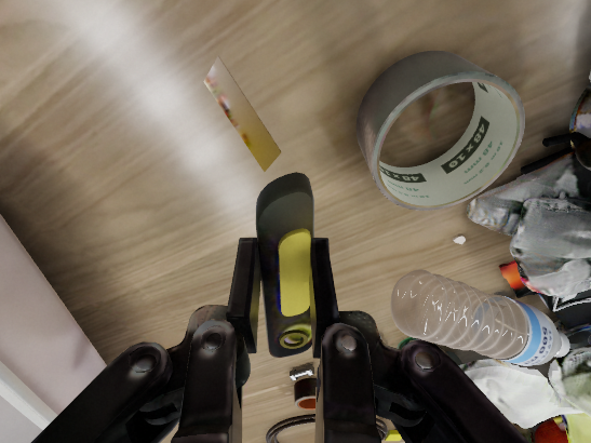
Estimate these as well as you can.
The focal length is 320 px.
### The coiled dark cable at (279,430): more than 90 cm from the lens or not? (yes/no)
No.

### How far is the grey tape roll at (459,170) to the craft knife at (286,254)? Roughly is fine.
~15 cm.

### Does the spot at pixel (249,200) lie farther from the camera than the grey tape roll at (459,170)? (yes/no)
Yes.

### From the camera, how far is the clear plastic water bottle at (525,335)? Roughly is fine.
~30 cm.

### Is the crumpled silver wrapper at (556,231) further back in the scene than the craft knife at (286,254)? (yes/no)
Yes.

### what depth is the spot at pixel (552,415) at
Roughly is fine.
~38 cm.

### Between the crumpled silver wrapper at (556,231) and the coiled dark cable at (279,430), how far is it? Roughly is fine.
~51 cm.

